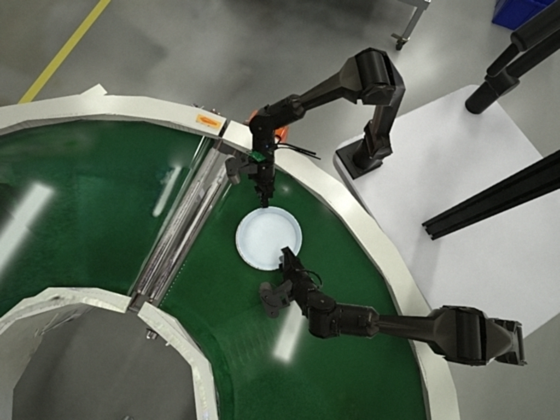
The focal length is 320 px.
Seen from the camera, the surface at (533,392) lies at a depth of 62.9 inches.
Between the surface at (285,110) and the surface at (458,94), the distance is 31.7 inches.
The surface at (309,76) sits 82.8 inches from the camera.
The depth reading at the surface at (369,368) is 32.7 inches.
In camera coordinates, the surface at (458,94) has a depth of 44.9 inches.
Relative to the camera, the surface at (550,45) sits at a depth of 35.4 inches.
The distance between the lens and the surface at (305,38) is 86.7 inches.
